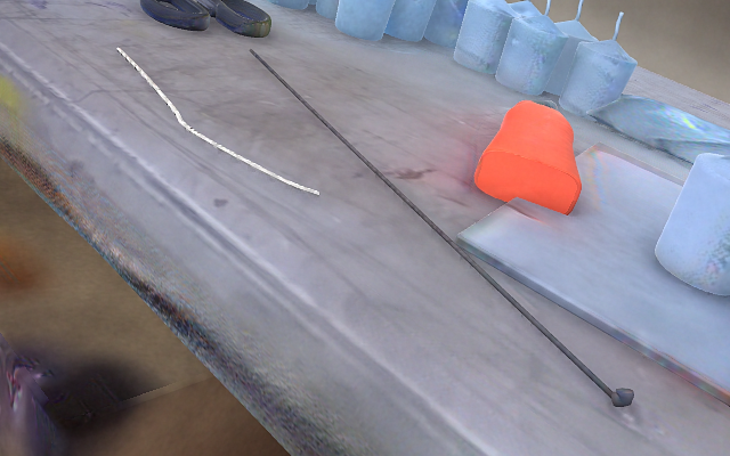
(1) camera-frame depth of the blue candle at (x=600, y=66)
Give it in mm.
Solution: 425 millimetres
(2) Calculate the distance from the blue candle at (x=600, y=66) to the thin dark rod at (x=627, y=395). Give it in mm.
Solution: 295 millimetres
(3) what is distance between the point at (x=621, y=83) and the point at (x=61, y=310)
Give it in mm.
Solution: 495 millimetres
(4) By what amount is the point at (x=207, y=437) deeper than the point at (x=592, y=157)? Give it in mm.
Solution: 305 millimetres
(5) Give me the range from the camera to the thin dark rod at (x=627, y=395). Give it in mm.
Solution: 177 millimetres
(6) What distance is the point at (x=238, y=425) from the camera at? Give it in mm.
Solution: 694 millimetres
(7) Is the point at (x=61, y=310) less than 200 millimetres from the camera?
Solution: No
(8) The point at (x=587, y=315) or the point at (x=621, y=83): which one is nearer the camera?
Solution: The point at (x=587, y=315)
